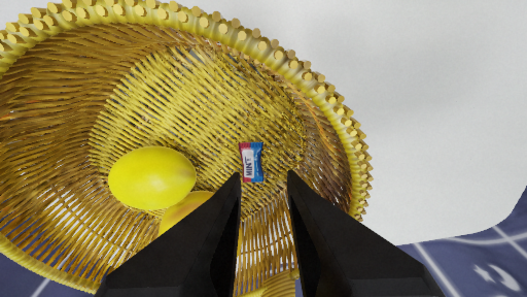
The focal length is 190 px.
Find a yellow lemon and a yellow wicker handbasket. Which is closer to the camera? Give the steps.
Yellow lemon: pixel (153, 172), depth: about 14.5 cm
Yellow wicker handbasket: pixel (39, 80), depth: about 10.5 cm
Compare the depths: 10.5 < 14.5
Answer: yellow wicker handbasket
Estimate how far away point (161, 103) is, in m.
0.166
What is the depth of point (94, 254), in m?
0.196
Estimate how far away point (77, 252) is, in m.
0.187
